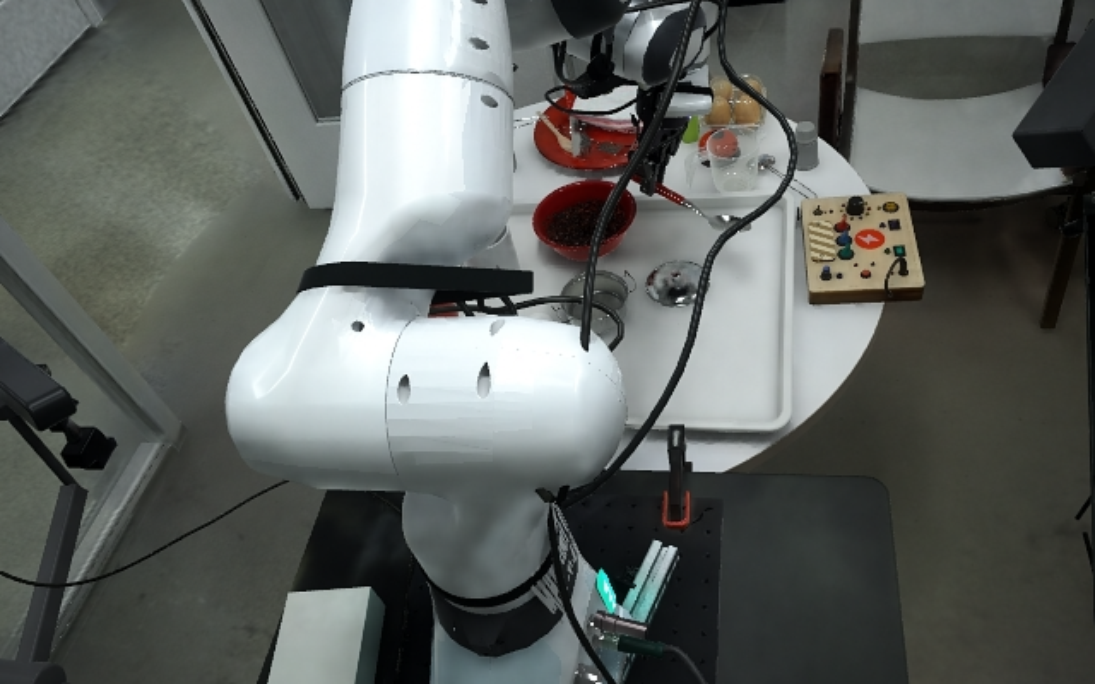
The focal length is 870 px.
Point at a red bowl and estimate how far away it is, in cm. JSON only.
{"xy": [563, 199], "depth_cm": 139.9}
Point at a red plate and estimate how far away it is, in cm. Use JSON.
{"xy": [597, 158], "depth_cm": 152.5}
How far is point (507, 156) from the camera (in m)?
0.54
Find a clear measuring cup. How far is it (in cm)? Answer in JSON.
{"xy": [728, 144], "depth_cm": 139.4}
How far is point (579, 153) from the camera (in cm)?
153.4
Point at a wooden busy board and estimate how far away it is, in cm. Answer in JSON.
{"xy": [837, 252], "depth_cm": 123.1}
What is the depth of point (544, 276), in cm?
135.3
